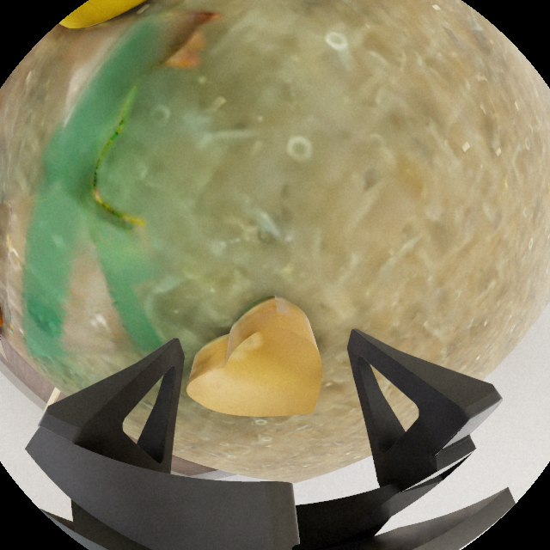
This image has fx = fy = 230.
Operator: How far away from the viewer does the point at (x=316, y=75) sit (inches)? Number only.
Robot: 2.8
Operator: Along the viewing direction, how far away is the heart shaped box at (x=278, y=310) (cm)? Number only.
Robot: 10.4
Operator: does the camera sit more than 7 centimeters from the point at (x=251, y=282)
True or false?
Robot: True.
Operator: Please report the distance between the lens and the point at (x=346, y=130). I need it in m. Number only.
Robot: 0.083
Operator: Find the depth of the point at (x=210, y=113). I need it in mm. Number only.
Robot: 76
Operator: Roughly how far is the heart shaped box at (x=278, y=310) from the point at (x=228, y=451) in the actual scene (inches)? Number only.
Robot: 8.7
